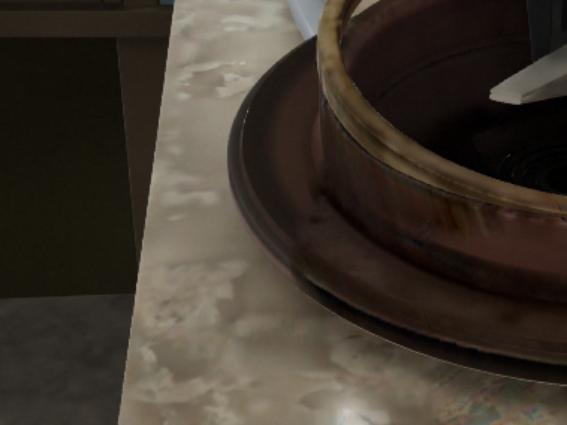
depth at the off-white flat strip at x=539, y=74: 11.8 in.
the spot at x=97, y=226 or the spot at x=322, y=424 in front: The spot at x=322, y=424.
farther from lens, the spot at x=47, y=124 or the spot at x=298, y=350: The spot at x=47, y=124.
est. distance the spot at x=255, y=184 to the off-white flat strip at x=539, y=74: 3.1 in.
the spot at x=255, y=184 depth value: 13.1 in.
